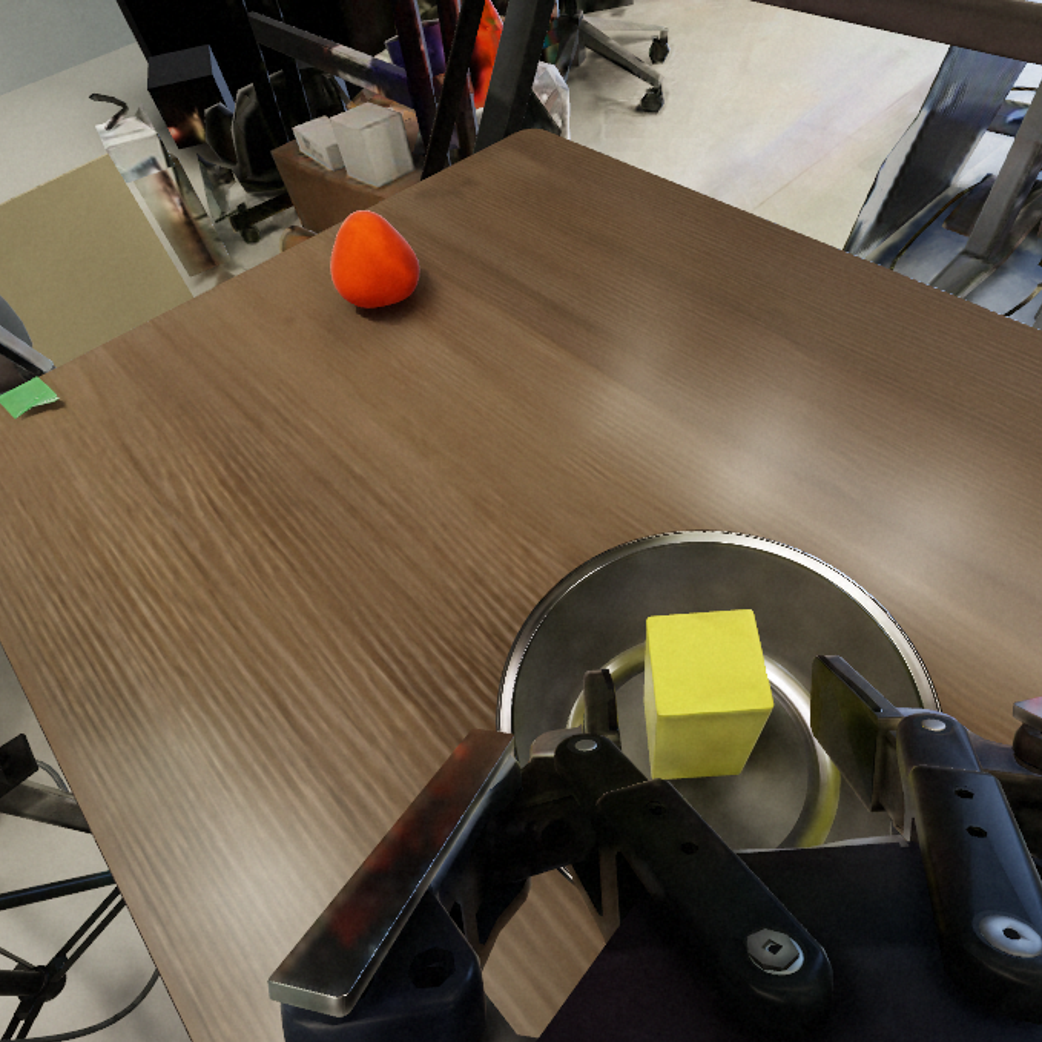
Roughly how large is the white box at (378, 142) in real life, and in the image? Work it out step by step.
Real size ≈ 15.3 cm
Opposite edges: (342, 155), (406, 133)
Apparent size = sqrt((406 - 342)^2 + (155 - 133)^2) = 68 px
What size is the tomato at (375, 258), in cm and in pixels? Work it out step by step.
Real size ≈ 4.6 cm
Opposite edges: (340, 294), (400, 234)
Apparent size = sqrt((400 - 340)^2 + (294 - 234)^2) = 85 px
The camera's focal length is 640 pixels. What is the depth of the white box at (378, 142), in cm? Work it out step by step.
Depth = focal length * real size / apparent size = 640 * 15.3 / 68 = 144.0 cm
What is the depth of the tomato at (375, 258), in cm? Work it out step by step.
Depth = focal length * real size / apparent size = 640 * 4.6 / 85 = 34.6 cm
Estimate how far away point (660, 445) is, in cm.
29.5
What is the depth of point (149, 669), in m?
0.253
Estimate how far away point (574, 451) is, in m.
0.298
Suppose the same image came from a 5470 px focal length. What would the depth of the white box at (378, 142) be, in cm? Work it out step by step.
Depth = focal length * real size / apparent size = 5470 * 15.3 / 68 = 1230.8 cm
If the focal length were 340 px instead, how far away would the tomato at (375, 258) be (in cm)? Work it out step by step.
Depth = focal length * real size / apparent size = 340 * 4.6 / 85 = 18.4 cm
